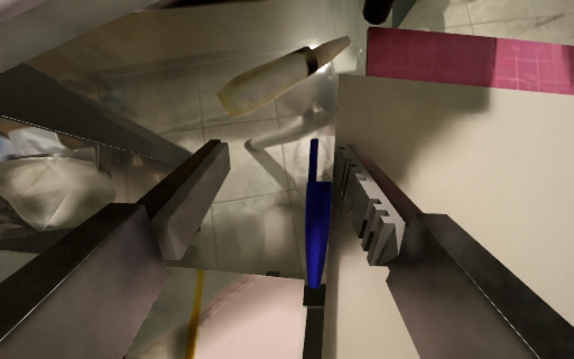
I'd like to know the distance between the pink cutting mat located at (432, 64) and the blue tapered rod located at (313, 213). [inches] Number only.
3.5
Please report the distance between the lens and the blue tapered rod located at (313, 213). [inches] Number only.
3.2
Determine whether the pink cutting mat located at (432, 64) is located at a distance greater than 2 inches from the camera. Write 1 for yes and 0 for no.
1
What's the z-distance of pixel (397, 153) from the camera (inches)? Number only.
3.6
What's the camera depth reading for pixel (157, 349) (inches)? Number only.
3.1
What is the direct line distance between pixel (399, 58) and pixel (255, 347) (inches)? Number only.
5.4
